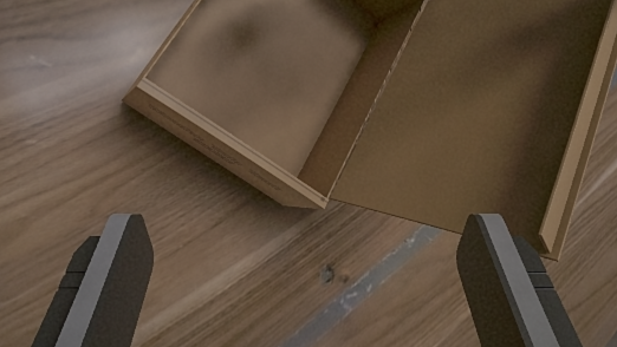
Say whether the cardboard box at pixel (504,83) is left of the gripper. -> nope
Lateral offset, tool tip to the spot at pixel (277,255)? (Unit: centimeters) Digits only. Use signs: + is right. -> -2.0
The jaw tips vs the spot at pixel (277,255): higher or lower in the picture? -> higher
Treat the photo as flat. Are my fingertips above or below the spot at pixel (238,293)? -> above
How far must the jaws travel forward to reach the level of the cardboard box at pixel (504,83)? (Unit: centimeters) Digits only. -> 16.1
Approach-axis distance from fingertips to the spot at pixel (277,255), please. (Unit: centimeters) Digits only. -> 14.0
